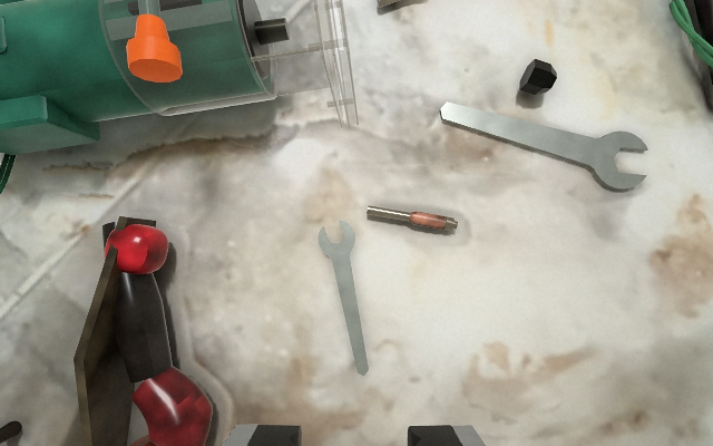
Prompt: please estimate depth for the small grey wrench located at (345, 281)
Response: Approx. 22.7 cm

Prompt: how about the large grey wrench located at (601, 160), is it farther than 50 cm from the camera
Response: Nope

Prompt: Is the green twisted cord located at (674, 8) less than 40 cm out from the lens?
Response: Yep

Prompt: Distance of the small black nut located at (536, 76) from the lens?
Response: Approx. 22.2 cm

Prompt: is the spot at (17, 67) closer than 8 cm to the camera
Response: Nope

